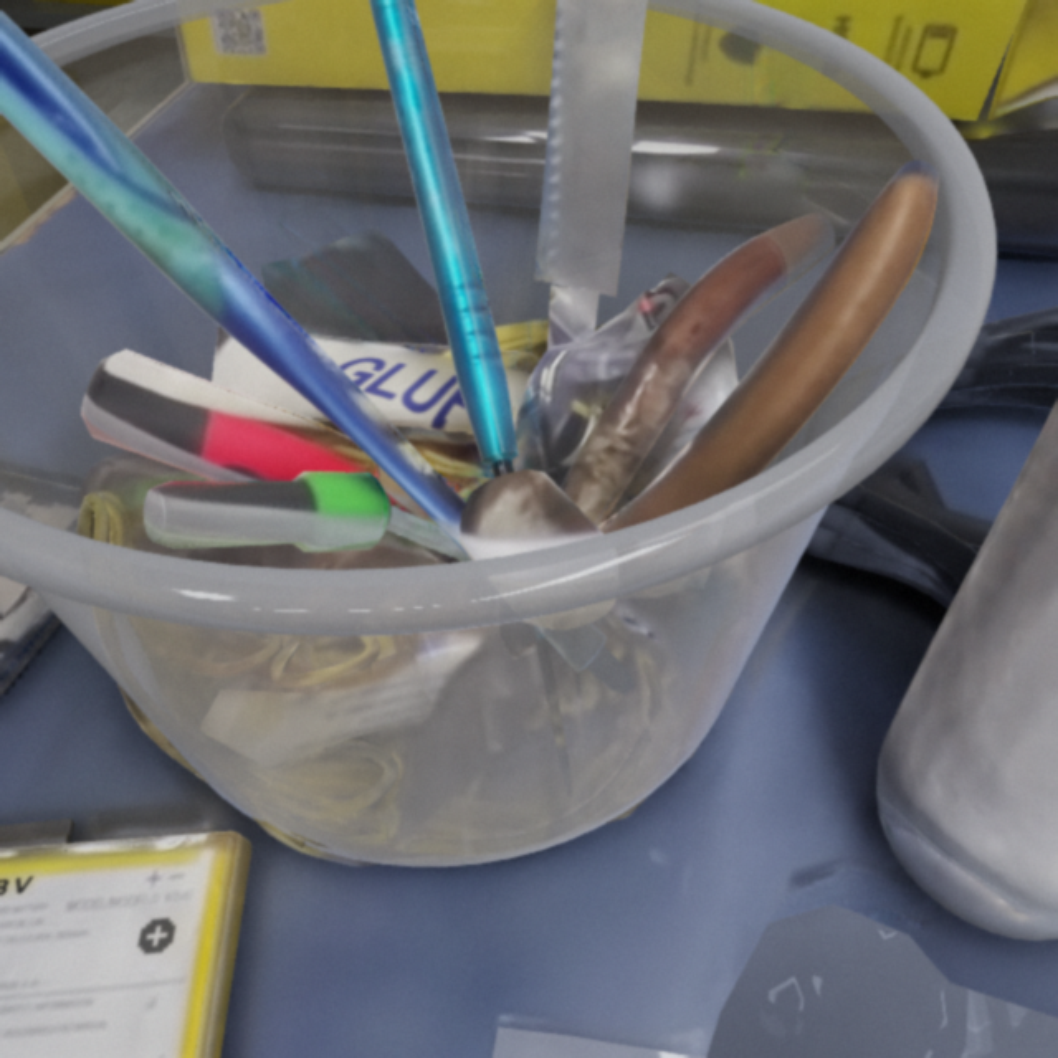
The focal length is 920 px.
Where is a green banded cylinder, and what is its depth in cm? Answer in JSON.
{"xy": [225, 516], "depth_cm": 11.9}
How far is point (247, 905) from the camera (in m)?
0.153
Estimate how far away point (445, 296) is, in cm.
15.6
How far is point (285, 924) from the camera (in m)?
0.150
